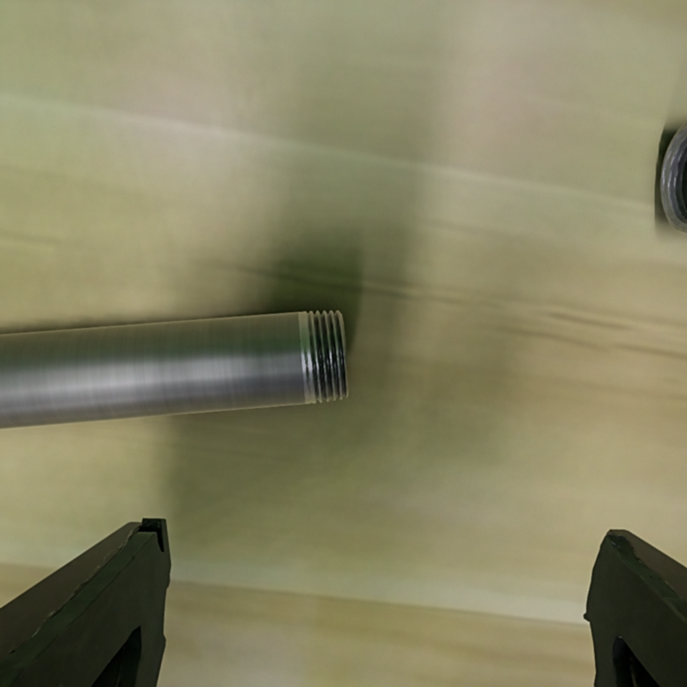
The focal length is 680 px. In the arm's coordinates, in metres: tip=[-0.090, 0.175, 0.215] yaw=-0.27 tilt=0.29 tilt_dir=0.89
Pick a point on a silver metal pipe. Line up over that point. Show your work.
Silver metal pipe: at (141, 376)
Where the gripper would land: (325, 350)
Gap right in the image ≈ -0.059 m
Gap up in the image ≈ -0.008 m
Image right, in the arm's axes = (cos(yaw), sin(yaw)) = (cos(-0.27), sin(-0.27)) = (0.964, -0.267)
Image up, in the arm's axes = (-sin(yaw), cos(yaw)) = (0.267, 0.964)
Move = gap right * image right + gap up * image up = -0.059 * (0.964, -0.267) + (-0.008) * (0.267, 0.964) = (-0.059, 0.008) m
Target = tip + move = (-0.090, 0.175) + (-0.059, 0.008) = (-0.149, 0.183) m
Length of the move = sqrt((-0.059)^2 + 0.008^2) = 0.060 m
Lined up before moving (within 0.02 m)? 0.060 >= 0.02, so no
